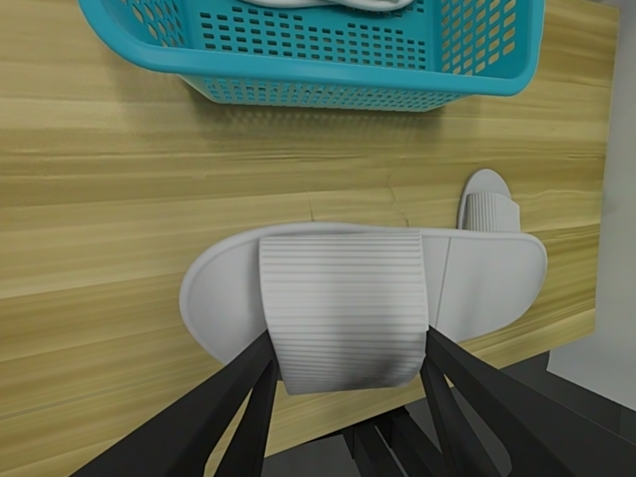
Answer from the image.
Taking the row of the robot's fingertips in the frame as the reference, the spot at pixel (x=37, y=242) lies above it.
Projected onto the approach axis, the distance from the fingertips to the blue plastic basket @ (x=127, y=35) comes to 0.108 metres.
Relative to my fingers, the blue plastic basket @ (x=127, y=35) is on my left.
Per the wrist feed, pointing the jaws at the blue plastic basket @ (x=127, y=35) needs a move up.
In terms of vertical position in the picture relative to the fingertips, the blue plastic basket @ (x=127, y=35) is further up.
